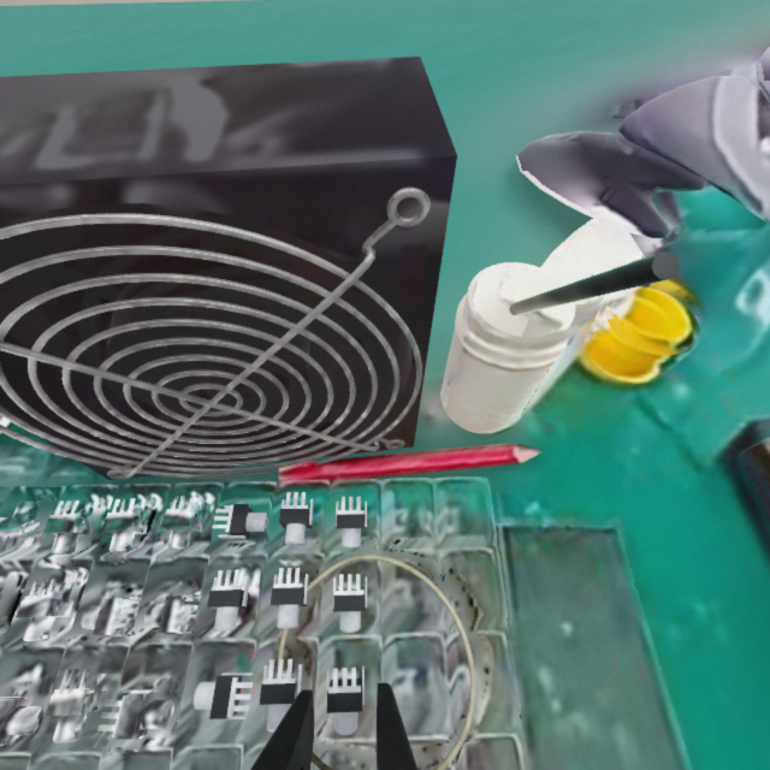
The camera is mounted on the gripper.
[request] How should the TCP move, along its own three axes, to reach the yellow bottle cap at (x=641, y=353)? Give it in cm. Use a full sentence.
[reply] Measured from the fingertips in the gripper frame, the yellow bottle cap at (x=641, y=353) lies 11.5cm right, 8.2cm up and 8.0cm forward.
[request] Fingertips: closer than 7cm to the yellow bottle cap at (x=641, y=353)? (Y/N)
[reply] N
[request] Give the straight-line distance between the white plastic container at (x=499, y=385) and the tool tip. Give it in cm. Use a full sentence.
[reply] Measured at the fingertips, my distance to the white plastic container at (x=499, y=385) is 10.2cm.
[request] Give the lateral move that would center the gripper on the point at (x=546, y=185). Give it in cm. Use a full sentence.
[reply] Centering the tool tip on the point at (x=546, y=185) calls for a sideways translation of 9.9cm right.
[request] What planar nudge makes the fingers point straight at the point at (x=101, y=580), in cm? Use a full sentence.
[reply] In the plane perpendicular to the gripper's axis, the tool must move to align with the point at (x=101, y=580) by 8.4cm left and 1.3cm up.
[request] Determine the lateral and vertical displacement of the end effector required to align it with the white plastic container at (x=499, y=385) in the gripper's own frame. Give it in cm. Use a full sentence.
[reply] The sideways and vertical offset from the gripper's axis to the white plastic container at (x=499, y=385) is 4.9cm right and 7.6cm up.
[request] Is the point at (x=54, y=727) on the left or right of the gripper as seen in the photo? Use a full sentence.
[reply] To line up with the point at (x=54, y=727), the gripper must shift left.
